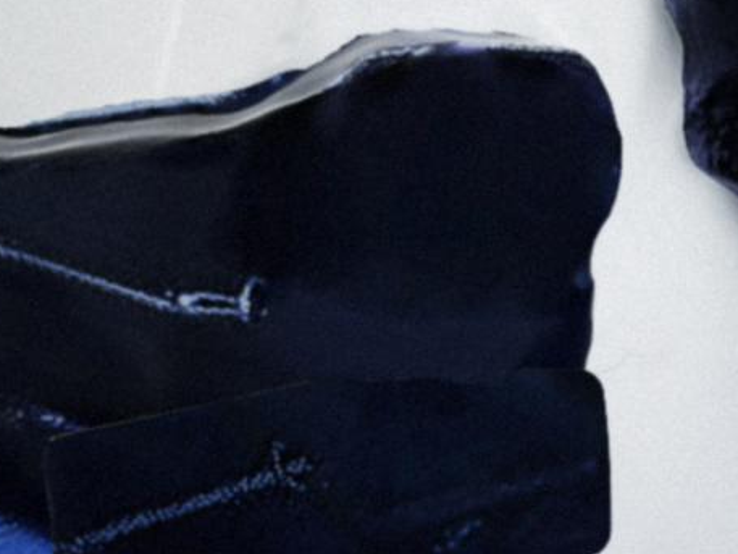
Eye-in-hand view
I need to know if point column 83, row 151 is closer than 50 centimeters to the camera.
Yes.
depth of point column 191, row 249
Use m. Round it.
~0.34 meters.
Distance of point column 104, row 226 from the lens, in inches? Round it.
~14 inches.
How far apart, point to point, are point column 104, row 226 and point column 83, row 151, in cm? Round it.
~5 centimeters.
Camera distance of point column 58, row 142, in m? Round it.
~0.42 meters.
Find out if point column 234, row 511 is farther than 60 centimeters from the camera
No.
